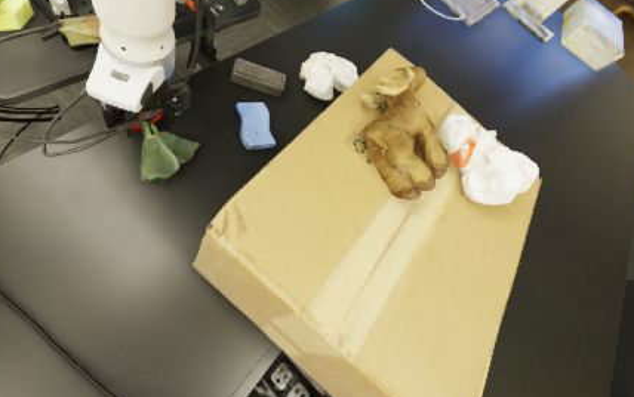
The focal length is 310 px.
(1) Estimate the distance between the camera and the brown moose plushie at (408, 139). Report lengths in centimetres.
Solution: 42.4 cm
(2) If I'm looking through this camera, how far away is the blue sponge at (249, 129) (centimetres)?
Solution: 66.7 cm
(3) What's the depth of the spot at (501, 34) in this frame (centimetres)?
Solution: 133.9 cm
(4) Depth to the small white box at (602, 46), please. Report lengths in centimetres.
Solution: 147.0 cm
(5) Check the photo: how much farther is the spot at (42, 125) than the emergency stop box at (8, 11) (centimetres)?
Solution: 68.8 cm
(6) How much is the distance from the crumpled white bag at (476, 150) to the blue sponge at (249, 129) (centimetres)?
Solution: 43.4 cm
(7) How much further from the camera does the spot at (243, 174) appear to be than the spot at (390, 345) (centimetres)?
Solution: 29.2 cm
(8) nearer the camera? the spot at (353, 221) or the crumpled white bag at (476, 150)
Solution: the spot at (353, 221)
